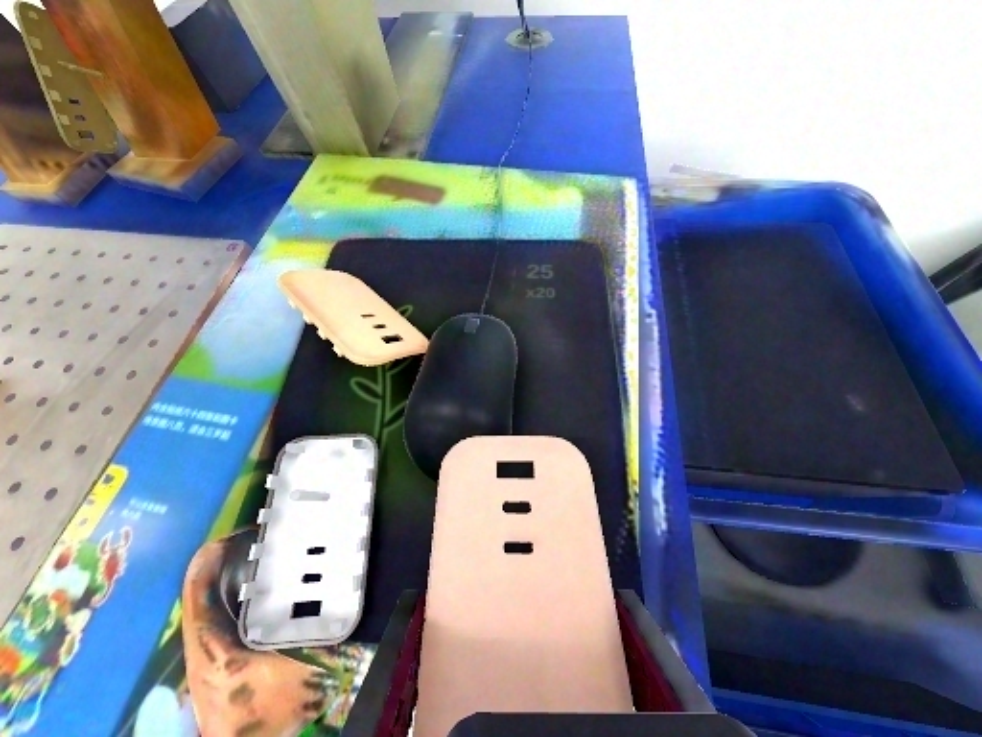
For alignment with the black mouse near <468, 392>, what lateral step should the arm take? 1.8 centimeters left
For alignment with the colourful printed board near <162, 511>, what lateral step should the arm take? 18.1 centimeters left
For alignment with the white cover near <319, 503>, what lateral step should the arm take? 9.6 centimeters left
